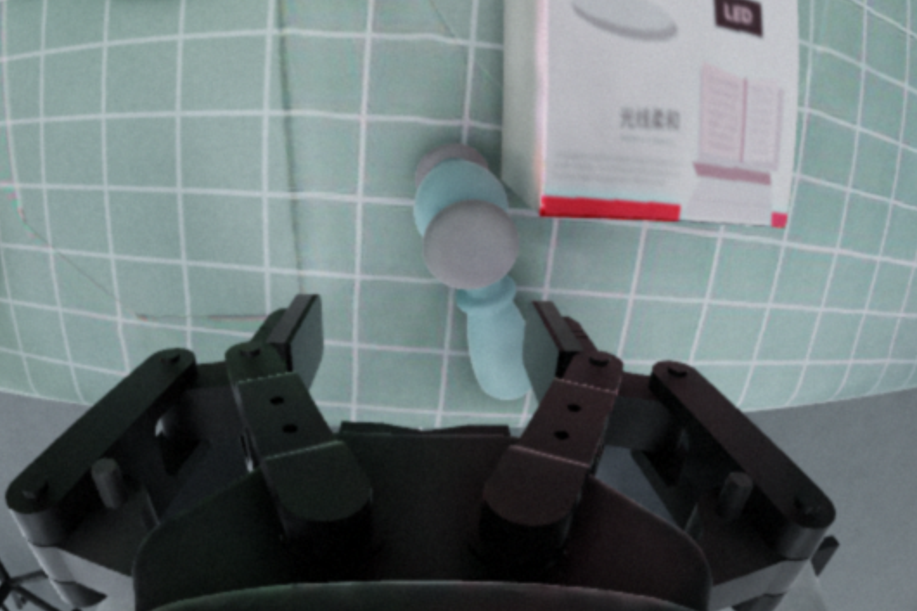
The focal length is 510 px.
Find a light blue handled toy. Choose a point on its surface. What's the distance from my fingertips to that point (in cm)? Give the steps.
Where the fingertips would meet: pixel (423, 328), depth ≈ 15.6 cm
Light blue handled toy: pixel (459, 241), depth ≈ 16.7 cm
Ahead = object depth - fingertip depth = 16.7 - 15.6 = 1.1 cm
Right of the fingertips ≈ 1.2 cm
Down from the fingertips ≈ -2.7 cm
Total distance = √(ahead² + right² + down²) = √(1.1² + 1.2² + (-2.7)²) = 3.2 cm
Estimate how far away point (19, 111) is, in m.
0.219
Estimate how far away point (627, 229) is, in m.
0.241
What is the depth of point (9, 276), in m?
0.252
